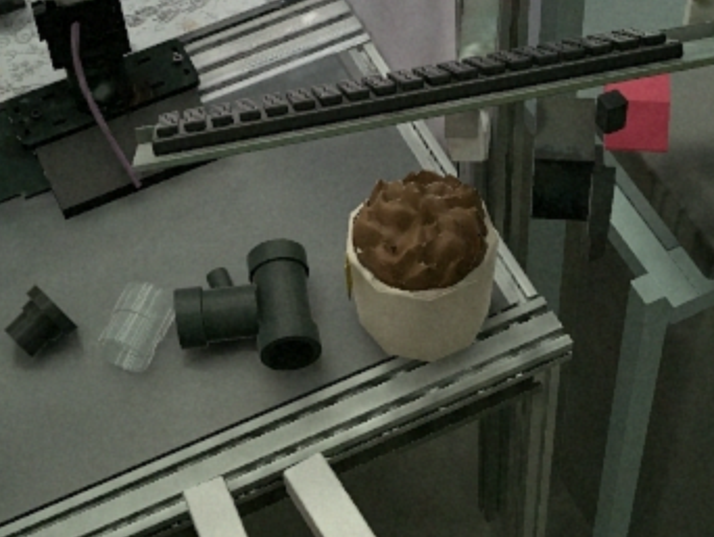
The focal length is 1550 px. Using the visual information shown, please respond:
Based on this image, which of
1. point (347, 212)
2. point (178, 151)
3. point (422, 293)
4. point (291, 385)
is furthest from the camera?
point (347, 212)

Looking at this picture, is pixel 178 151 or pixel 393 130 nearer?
pixel 178 151

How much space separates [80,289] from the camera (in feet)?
4.971

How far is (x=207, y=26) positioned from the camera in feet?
5.614

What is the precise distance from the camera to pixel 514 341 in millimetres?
1454

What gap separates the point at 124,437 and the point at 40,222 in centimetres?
27.5

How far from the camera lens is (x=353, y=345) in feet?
4.786

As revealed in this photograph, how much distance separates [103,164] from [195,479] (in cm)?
37.5

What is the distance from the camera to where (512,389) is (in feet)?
4.943

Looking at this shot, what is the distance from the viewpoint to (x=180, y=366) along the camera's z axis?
1456mm

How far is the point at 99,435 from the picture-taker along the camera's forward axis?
141.7 centimetres

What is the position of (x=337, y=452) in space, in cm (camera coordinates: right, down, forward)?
(-1.8, 16.9, 142.2)

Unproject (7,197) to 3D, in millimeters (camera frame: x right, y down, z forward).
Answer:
(-360, -73, 1582)

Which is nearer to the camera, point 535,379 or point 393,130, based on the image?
point 535,379

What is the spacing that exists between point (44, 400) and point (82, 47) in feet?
1.223

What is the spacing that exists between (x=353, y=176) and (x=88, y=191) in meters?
0.270

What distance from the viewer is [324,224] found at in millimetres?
1545

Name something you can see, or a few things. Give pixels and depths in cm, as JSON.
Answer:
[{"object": "long black toothed strip", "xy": [176, 132], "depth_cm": 104.9}, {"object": "clear pipe fitting", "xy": [145, 314], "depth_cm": 143.1}, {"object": "beige pot", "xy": [403, 314], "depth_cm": 137.7}, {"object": "grey pipe tee", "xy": [211, 320], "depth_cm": 142.8}, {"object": "black pipe socket", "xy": [26, 324], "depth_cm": 144.4}]
